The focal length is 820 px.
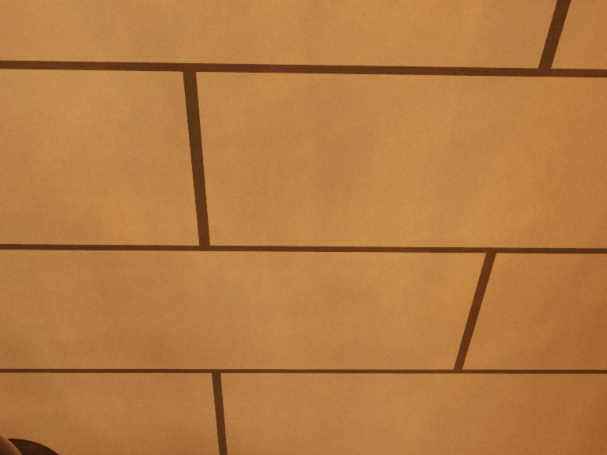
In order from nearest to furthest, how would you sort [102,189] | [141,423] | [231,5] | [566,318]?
1. [231,5]
2. [102,189]
3. [566,318]
4. [141,423]

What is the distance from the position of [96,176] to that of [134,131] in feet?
0.038

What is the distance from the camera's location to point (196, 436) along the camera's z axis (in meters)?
0.186

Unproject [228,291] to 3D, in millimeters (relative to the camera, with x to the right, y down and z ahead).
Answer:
(-14, 12, 149)

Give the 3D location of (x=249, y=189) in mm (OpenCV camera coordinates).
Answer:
(-9, -6, 130)

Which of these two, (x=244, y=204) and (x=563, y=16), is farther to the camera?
(x=244, y=204)

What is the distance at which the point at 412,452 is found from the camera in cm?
19.2

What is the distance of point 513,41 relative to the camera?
0.111 metres

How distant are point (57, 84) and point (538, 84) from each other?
68 millimetres

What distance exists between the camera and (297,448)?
0.624 ft

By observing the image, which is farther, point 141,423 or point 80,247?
point 141,423

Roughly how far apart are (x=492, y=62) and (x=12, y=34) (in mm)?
65

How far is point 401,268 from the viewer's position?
0.145m

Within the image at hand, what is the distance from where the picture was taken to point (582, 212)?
13.5 cm

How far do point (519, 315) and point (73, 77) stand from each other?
0.301ft

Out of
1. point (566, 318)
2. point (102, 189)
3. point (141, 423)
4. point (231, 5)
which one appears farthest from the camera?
point (141, 423)

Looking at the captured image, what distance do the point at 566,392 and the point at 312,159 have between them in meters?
0.087

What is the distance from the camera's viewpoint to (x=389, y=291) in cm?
14.9

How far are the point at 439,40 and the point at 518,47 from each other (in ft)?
0.037

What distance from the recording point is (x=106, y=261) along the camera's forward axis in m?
0.142

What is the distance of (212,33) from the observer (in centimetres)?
10.9

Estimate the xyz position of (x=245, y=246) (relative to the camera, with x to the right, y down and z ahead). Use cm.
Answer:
(-1.0, 0.3, 14.0)
